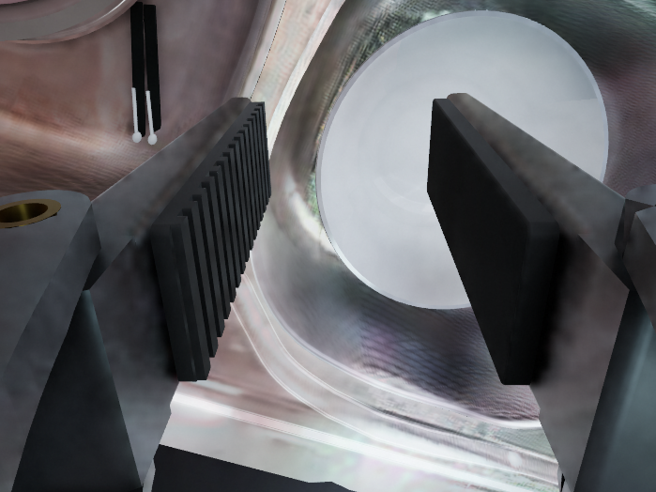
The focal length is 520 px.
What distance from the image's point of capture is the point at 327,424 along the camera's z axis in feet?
0.99

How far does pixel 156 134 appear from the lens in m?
0.39

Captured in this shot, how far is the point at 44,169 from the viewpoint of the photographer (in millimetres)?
364

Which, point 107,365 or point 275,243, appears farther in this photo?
point 275,243

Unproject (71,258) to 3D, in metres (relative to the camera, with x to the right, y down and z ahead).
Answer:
(-0.018, 0.001, 0.037)

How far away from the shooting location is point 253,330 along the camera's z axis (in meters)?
0.28

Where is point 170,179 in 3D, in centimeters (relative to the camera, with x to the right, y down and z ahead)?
(-1.9, -0.8, 6.2)

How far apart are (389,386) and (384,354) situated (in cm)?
3.1

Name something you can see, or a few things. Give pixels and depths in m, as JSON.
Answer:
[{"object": "black utensils", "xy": [135, 57], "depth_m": 0.372}]

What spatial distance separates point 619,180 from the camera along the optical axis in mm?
400

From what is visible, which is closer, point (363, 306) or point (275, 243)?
point (275, 243)

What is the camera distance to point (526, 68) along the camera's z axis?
0.36 meters

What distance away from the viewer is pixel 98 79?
37.6 cm

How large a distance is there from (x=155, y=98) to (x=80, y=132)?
6.2cm

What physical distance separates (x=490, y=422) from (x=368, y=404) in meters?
0.08

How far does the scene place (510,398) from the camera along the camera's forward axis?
36.0 cm

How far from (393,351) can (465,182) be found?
28.8cm

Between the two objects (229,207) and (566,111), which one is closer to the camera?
(229,207)
